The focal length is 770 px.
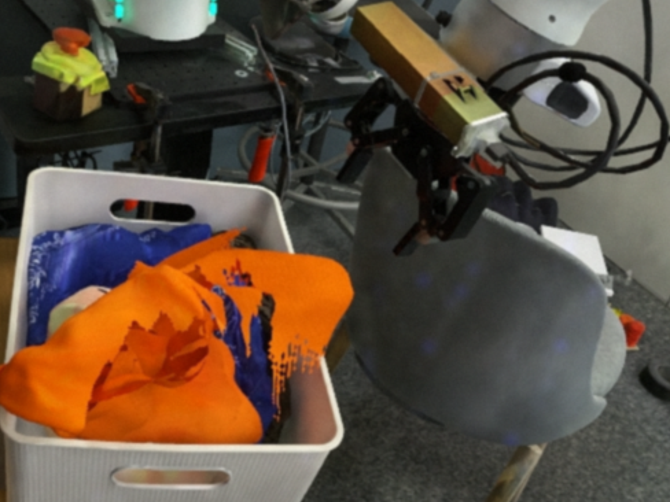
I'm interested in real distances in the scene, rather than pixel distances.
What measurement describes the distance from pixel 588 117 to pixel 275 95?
2.042 ft

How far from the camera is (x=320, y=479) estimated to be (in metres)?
1.655

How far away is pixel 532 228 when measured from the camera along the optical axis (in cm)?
256.9

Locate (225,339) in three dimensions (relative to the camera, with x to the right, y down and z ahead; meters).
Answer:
(-0.114, 0.092, 0.804)

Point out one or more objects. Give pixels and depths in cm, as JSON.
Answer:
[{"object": "white bin", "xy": [66, 495], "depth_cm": 65.4}, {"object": "yellow block", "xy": [62, 73], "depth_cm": 91.8}]

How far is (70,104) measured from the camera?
94.2 cm

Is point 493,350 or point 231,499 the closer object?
point 231,499

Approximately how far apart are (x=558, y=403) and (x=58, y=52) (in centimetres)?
89.2

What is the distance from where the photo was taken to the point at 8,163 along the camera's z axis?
6.995 ft

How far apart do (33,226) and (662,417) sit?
5.780 ft

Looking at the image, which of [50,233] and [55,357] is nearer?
[55,357]

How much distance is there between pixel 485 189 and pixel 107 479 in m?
0.392

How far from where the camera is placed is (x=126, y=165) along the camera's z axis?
1.002 m

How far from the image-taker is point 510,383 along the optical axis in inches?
47.17

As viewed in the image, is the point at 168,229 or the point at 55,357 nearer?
the point at 55,357

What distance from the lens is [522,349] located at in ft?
3.762

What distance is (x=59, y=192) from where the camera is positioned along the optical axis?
877 mm

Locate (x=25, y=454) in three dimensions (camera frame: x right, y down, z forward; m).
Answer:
(-0.247, 0.163, 0.601)
